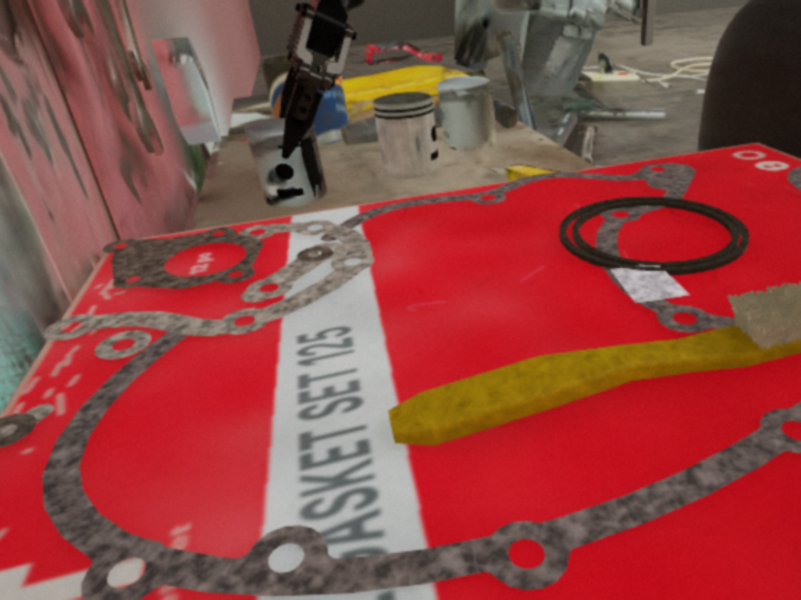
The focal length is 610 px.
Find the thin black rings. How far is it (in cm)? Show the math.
Pixel: (586, 245)
Edges: (571, 233), (739, 233)
Size in pixels = 739 - 571 = 168 px
True size: about 5.8 cm
Distance = focal length * true size / size in pixels = 610 * 5.8 / 168 = 21.1 cm
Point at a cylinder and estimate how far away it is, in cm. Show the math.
Pixel: (397, 120)
Edges: (401, 93), (413, 177)
Size in pixels = sqrt((413 - 401)^2 + (177 - 93)^2) = 85 px
True size: about 7.7 cm
Distance = focal length * true size / size in pixels = 610 * 7.7 / 85 = 55.3 cm
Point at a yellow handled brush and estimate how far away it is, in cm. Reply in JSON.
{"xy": [796, 317], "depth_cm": 14.5}
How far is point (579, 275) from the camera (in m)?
0.198
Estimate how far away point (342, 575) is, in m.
0.105
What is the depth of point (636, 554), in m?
0.106
